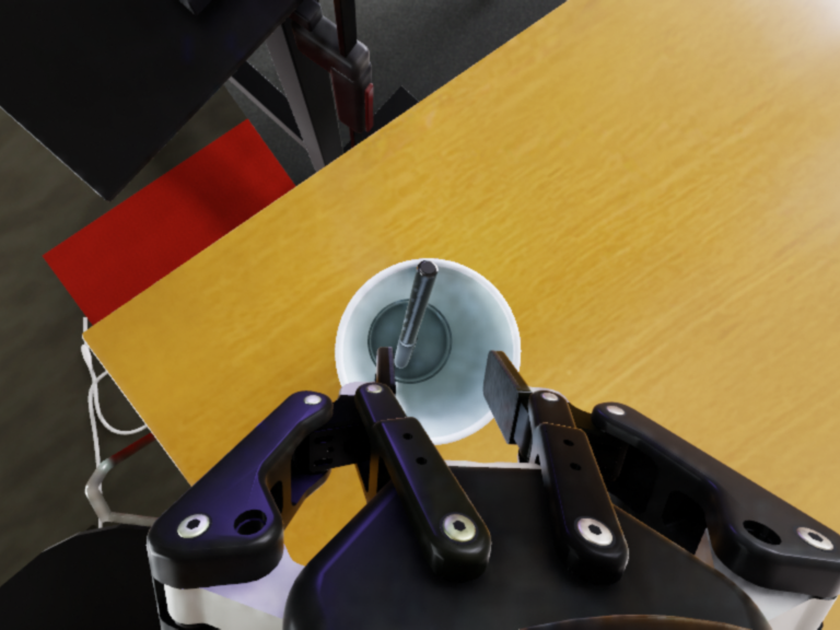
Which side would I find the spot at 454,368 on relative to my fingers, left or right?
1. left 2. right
2
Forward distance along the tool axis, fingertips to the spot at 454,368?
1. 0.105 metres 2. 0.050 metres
1
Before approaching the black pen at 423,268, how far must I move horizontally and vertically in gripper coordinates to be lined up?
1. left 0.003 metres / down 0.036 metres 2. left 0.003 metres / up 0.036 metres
2
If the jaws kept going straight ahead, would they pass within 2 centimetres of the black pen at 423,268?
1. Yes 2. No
2
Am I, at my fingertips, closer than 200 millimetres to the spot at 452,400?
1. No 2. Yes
2
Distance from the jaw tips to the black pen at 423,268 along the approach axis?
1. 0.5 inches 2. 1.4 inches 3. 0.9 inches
2
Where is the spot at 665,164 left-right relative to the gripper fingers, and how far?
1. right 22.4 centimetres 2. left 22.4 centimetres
1
